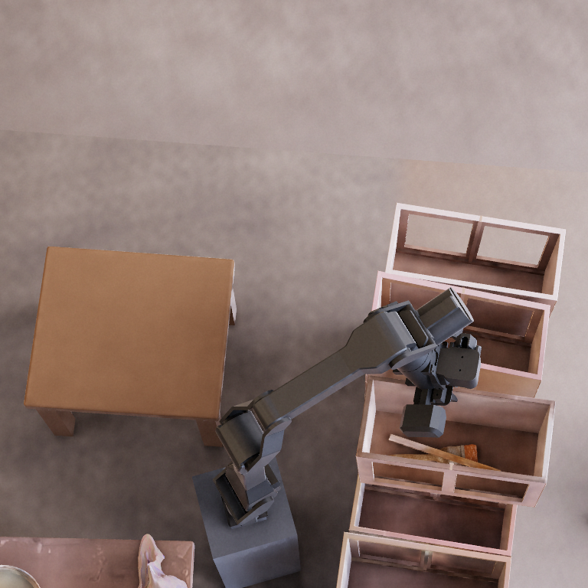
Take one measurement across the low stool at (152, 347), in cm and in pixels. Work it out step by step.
True size: about 34.1 cm
Edge pixels: (33, 339), (225, 353)
Size in the image = sqrt((225 - 33)^2 + (353 - 339)^2) = 193 px
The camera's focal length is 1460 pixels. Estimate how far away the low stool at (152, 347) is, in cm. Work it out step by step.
Depth = focal length * true size / size in the image = 1460 * 34.1 / 193 = 258.0 cm
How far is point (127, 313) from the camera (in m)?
2.60
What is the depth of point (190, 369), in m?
2.57
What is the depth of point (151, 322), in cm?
259.7
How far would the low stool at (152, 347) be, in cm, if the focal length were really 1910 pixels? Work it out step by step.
Depth = focal length * true size / size in the image = 1910 * 34.1 / 193 = 337.5 cm
